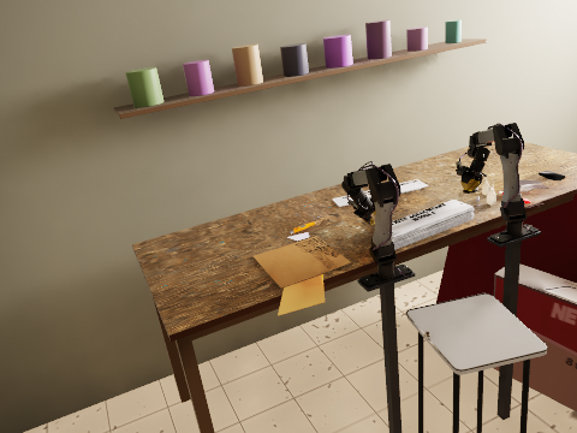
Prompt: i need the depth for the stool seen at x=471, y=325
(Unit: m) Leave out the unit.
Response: 2.0

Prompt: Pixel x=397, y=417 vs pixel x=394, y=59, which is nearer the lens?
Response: pixel x=397, y=417

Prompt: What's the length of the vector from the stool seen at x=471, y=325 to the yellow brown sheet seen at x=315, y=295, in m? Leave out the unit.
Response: 0.6

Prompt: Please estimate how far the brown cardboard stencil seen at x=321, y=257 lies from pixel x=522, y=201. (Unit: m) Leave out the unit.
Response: 0.9

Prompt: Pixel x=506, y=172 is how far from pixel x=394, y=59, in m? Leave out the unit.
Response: 1.1

